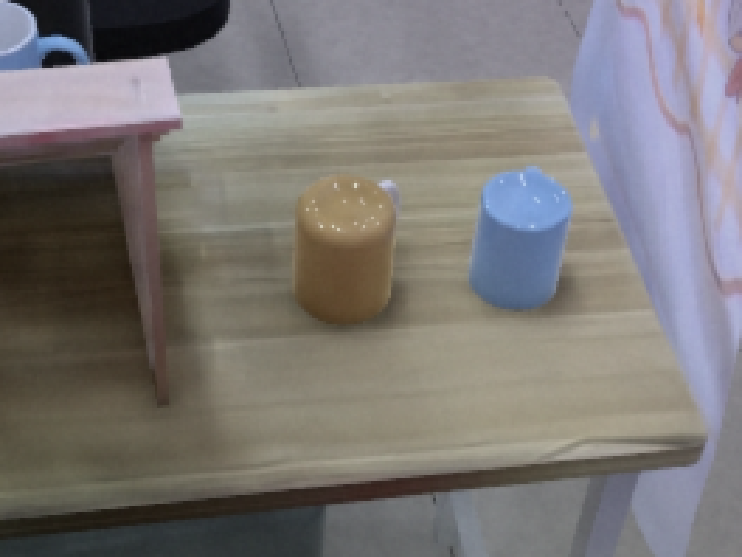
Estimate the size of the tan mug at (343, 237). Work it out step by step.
Real size ~ 12.3 cm
Edges: (334, 322), (351, 177)
Apparent size = sqrt((351 - 334)**2 + (322 - 177)**2) = 146 px
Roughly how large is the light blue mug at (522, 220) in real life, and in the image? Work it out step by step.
Real size ~ 12.8 cm
Edges: (505, 308), (534, 166)
Apparent size = sqrt((534 - 505)**2 + (308 - 166)**2) = 145 px
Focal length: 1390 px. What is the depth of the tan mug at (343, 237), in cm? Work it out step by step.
Depth = focal length * real size / apparent size = 1390 * 12.3 / 146 = 117.1 cm
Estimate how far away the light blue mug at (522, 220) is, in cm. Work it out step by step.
Depth = focal length * real size / apparent size = 1390 * 12.8 / 145 = 122.7 cm
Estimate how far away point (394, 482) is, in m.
1.074
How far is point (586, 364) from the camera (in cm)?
117.2
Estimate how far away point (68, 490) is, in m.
1.037
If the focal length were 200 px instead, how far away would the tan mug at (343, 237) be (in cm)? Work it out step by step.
Depth = focal length * real size / apparent size = 200 * 12.3 / 146 = 16.8 cm
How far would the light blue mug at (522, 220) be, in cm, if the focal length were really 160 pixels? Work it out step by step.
Depth = focal length * real size / apparent size = 160 * 12.8 / 145 = 14.1 cm
